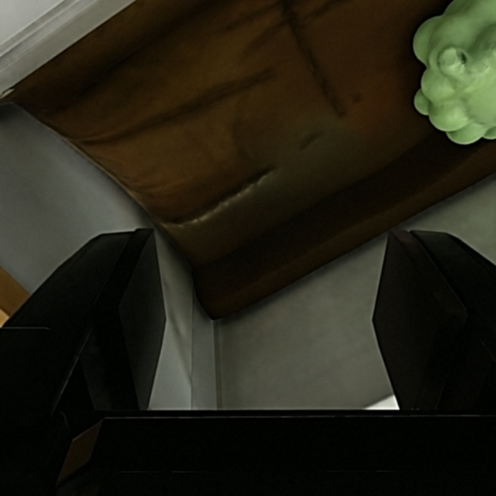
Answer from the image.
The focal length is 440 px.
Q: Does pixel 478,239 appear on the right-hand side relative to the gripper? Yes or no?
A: yes
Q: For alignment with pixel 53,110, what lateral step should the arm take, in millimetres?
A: About 76 millimetres left.
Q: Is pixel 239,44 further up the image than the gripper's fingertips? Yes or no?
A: Yes.
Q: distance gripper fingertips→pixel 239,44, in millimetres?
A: 108 millimetres.
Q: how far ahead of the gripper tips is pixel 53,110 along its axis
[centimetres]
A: Roughly 8.9 centimetres.
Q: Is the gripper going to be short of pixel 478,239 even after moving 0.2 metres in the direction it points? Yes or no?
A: no
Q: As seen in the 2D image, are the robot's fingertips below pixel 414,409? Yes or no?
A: No.
